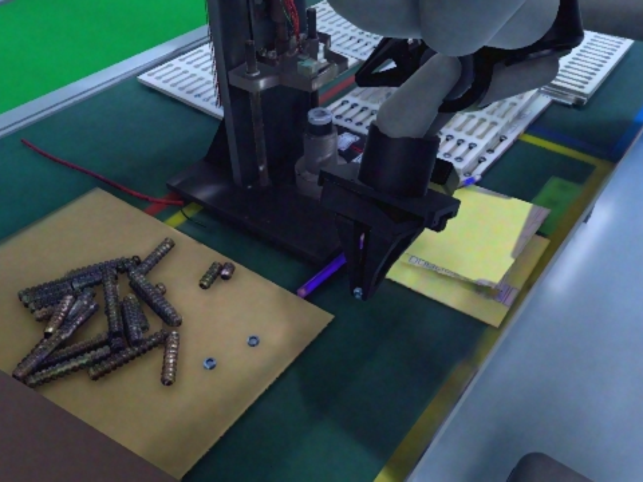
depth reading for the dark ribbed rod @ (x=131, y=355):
53 centimetres
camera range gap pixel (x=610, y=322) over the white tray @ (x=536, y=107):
72 centimetres
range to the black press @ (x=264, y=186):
68 centimetres
